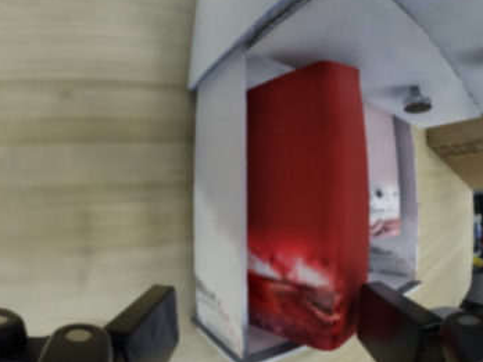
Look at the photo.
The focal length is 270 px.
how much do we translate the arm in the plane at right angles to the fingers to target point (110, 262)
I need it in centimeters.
I'd say 7.2 centimeters to the left and 0.9 centimeters up.

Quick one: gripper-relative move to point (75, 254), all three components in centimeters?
You'd move 8.6 centimeters to the left, 1.3 centimeters up and 1.7 centimeters forward.

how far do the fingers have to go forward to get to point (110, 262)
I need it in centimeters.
Point (110, 262): 2.6 centimeters.

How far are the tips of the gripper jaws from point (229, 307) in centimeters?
2.0 centimeters from the fingertips.

